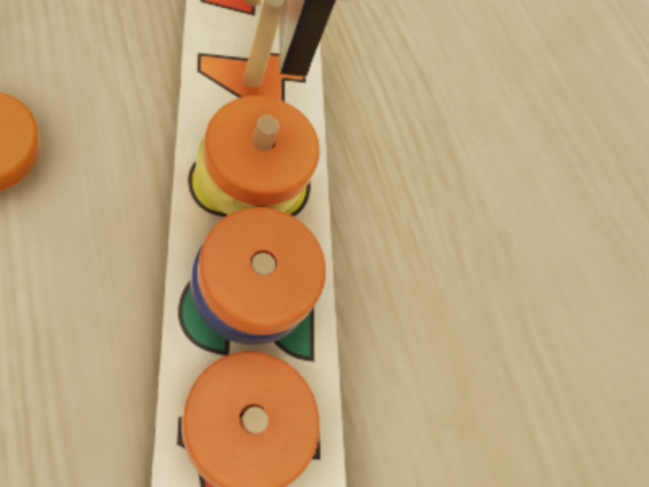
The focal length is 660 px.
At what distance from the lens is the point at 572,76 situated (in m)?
0.299

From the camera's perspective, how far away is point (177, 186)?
21.3 cm

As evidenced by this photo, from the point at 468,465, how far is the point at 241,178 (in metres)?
0.112

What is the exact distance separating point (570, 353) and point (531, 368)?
0.016 metres

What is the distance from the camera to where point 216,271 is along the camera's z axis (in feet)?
0.599

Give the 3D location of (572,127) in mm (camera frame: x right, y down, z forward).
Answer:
(101, -49, 286)

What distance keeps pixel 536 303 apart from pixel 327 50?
127 mm

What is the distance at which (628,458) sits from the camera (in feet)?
0.754

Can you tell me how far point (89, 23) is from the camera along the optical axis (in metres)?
0.247

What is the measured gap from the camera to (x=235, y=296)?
0.181m

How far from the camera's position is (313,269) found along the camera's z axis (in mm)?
190

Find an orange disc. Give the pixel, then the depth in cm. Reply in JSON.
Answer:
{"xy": [277, 457], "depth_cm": 17.7}

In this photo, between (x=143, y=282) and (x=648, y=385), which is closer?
(x=143, y=282)

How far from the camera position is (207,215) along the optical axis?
21.2 centimetres

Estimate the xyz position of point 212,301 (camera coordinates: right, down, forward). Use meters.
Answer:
(-0.032, 0.016, 0.181)

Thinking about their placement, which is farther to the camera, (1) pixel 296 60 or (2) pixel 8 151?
(2) pixel 8 151

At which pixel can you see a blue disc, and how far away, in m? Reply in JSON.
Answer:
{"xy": [238, 337], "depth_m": 0.190}

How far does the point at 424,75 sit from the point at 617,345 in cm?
12.5
